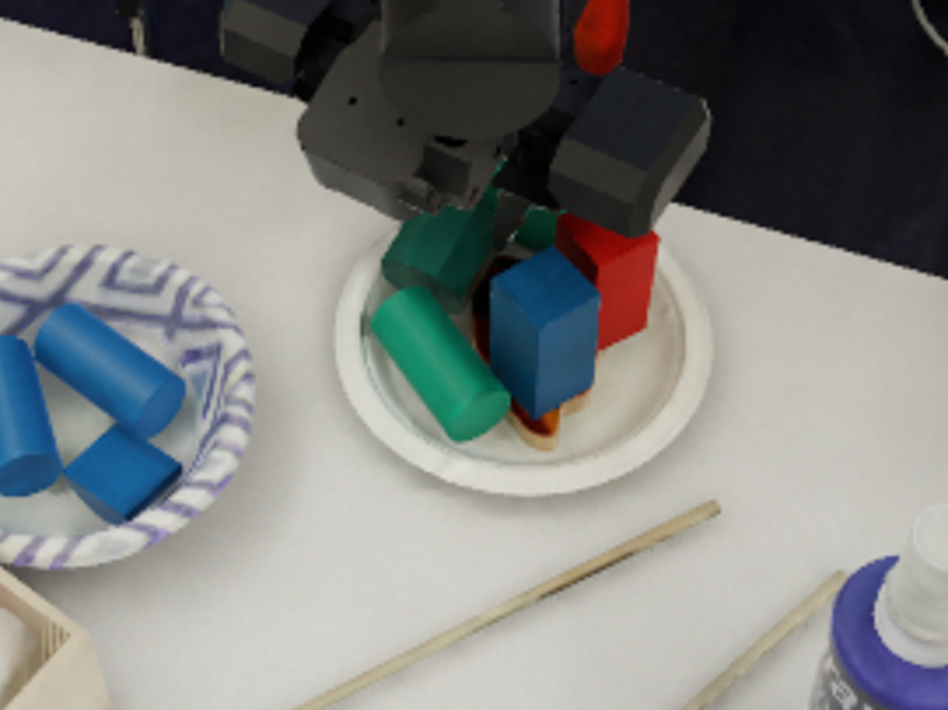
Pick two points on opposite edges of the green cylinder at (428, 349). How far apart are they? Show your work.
True size ≈ 6.6 cm
Opposite edges: (390, 297), (489, 430)
Size in the image = √((489 − 390)² + (430 − 297)²) = 166 px
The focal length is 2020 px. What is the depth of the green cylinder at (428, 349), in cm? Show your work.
Distance = focal length × true size ÷ size in the image = 2020 × 6.6 ÷ 166 = 80.3 cm
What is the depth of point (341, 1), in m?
0.79
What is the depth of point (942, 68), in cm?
191.5
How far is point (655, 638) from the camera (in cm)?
74.6
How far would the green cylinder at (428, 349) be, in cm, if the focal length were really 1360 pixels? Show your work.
Distance = focal length × true size ÷ size in the image = 1360 × 6.6 ÷ 166 = 54.1 cm
